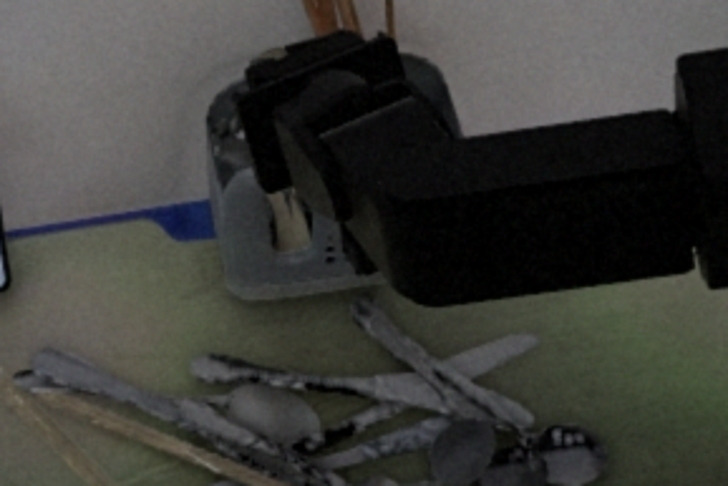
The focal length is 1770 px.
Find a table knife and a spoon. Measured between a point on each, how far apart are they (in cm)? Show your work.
Table knife: at (406, 391), depth ≈ 117.1 cm
Spoon: at (260, 416), depth ≈ 115.4 cm
Gap across the image ≈ 9.7 cm
Depth gap = 117.1 - 115.4 = 1.7 cm
Distance = √(gap across the image² + depth gap²) = √(9.7² + 1.7²) = 9.8 cm
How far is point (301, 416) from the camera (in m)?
1.157
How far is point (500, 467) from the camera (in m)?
1.137
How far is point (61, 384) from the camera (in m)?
1.172
